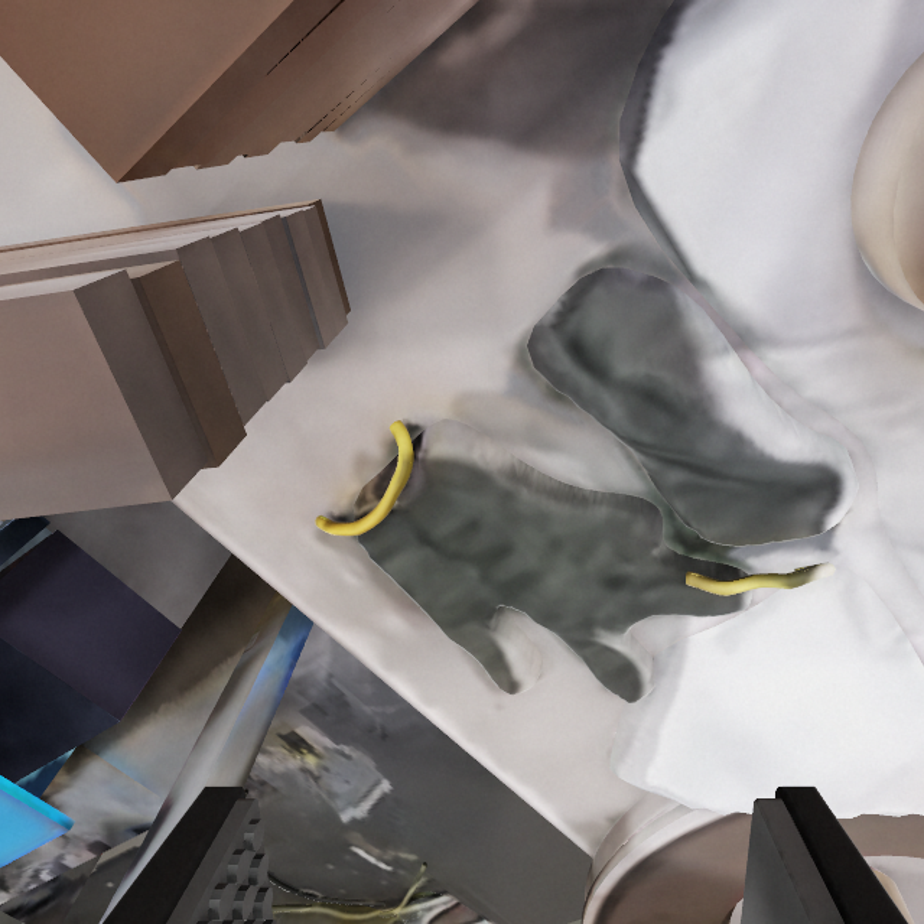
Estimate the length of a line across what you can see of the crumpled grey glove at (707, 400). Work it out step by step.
True size ~ 6.2 cm
Endpoints: (644, 466), (743, 364)
Size in pixels = sqrt((743 - 644)**2 + (466 - 364)**2) = 142 px
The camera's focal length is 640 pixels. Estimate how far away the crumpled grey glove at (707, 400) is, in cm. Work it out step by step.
Distance = focal length * true size / size in pixels = 640 * 6.2 / 142 = 27.9 cm
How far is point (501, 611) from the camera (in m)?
0.35
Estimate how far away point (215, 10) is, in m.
0.10
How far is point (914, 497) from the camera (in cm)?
31.2
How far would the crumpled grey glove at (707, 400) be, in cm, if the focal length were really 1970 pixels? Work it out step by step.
Distance = focal length * true size / size in pixels = 1970 * 6.2 / 142 = 86.0 cm
